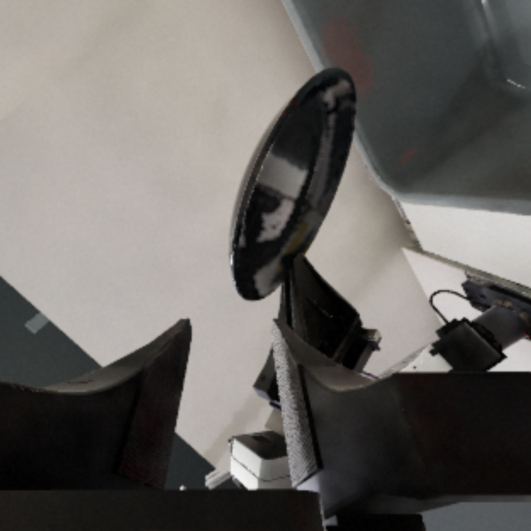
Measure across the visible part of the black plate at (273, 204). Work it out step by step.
True size: about 13.9 cm
Edges: (243, 298), (336, 66)
Apparent size = sqrt((336 - 243)^2 + (298 - 66)^2) = 250 px
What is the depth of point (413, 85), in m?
0.307
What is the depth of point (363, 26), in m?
0.287
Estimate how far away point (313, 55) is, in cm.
30.0
